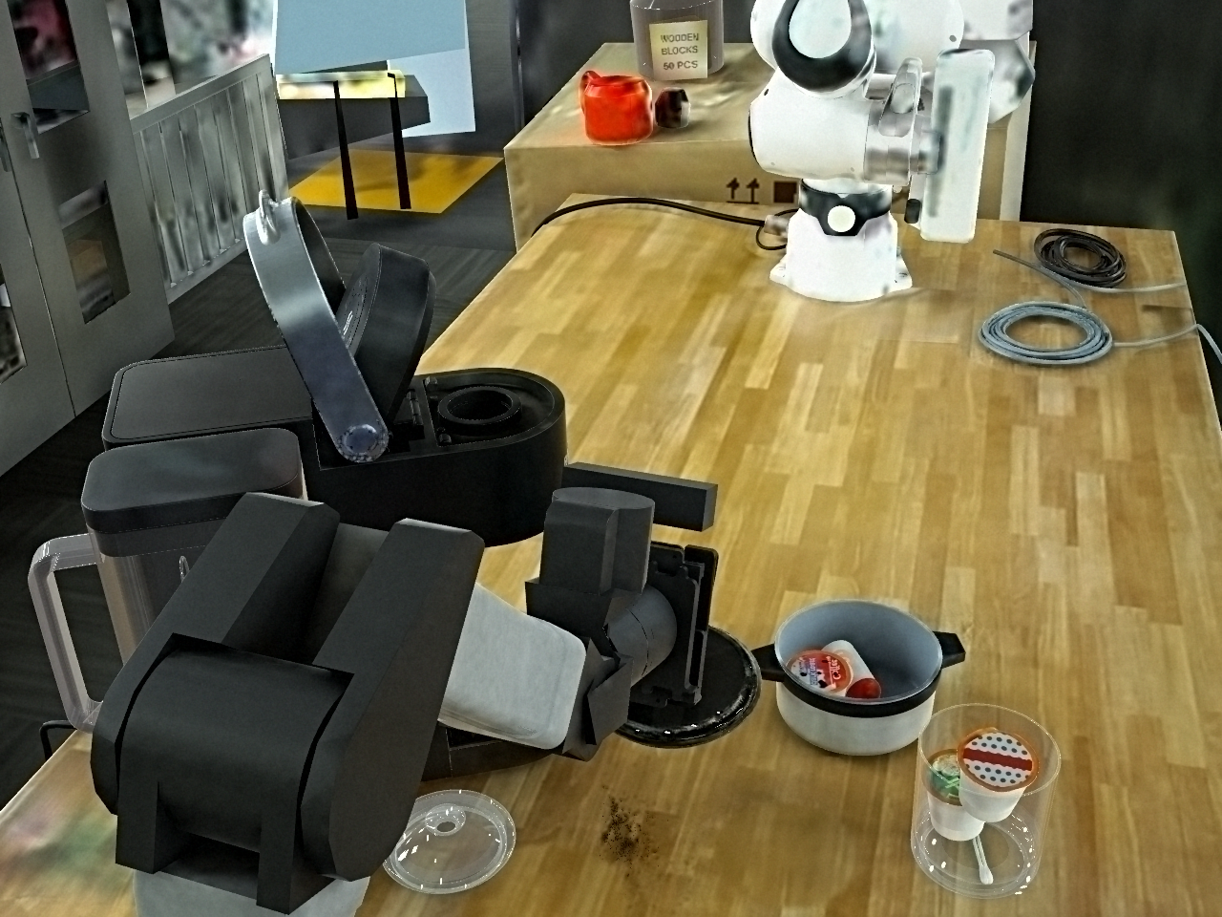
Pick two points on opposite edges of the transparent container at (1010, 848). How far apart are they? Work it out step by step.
Real size ≈ 12.5 cm
Edge pixels: (977, 897), (993, 705)
Apparent size = √((993 − 977)² + (897 − 705)²) = 193 px
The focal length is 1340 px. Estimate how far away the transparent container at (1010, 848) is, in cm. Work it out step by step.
Distance from the camera = focal length × real size / apparent size = 1340 × 12.5 / 193 = 86.8 cm
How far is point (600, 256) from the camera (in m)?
1.905
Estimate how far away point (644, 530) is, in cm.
72.9
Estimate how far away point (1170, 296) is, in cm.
172.1
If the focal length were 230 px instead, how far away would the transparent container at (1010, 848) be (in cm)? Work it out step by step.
Distance from the camera = focal length × real size / apparent size = 230 × 12.5 / 193 = 14.9 cm
